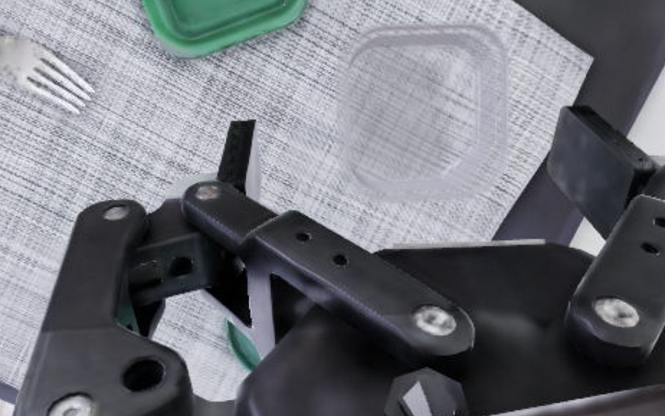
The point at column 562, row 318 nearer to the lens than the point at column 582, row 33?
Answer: yes
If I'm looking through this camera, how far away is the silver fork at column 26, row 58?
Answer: around 0.283 meters
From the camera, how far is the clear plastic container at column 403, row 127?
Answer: around 0.318 meters
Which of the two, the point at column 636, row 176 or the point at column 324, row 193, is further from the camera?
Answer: the point at column 324, row 193
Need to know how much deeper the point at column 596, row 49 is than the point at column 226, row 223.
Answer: around 0.228 meters
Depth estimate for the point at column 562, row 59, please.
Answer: around 0.326 meters
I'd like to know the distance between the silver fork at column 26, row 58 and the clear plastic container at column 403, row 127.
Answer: around 0.212 meters
